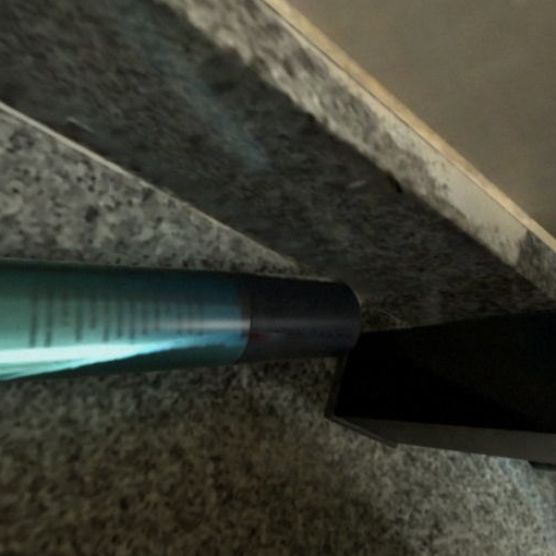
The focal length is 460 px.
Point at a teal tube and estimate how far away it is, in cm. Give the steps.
Pixel: (70, 309)
Endpoints: (81, 377), (88, 262)
Apparent size = √((88 − 81)² + (377 − 262)²) = 115 px
True size ≈ 2.6 cm
Distance from the camera = focal length × true size ÷ apparent size = 460 × 2.6 ÷ 115 = 10.4 cm
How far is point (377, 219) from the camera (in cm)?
13.3
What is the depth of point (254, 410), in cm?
15.0
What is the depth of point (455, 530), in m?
0.194
